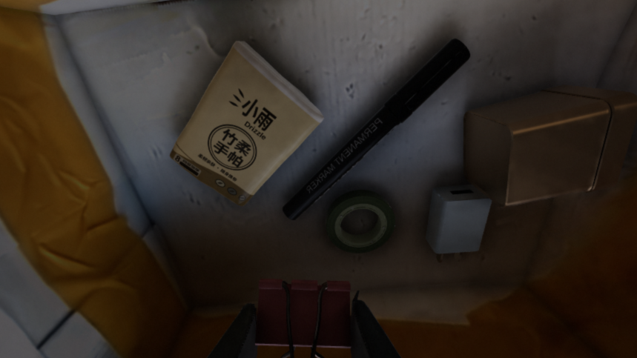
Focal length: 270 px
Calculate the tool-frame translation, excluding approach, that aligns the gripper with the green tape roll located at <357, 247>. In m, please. right by 0.037 metres, then down by 0.043 metres
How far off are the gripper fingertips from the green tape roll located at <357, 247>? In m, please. approximately 0.106 metres
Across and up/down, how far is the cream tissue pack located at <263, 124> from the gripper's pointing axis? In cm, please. left by 2.3 centimetres, then up by 4.8 centimetres
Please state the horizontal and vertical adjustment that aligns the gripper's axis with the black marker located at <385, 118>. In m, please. right by 0.044 metres, then up by 0.049 metres
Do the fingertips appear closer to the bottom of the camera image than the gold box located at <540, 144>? yes
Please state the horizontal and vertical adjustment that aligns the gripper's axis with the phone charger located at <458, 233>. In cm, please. right by 10.1 centimetres, then down by 2.3 centimetres
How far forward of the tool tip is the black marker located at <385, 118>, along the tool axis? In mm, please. approximately 90 millimetres
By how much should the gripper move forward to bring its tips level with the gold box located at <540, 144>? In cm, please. approximately 5.8 centimetres
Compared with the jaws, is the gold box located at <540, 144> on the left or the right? right
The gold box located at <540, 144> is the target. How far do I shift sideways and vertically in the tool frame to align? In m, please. right by 0.108 metres, then up by 0.045 metres
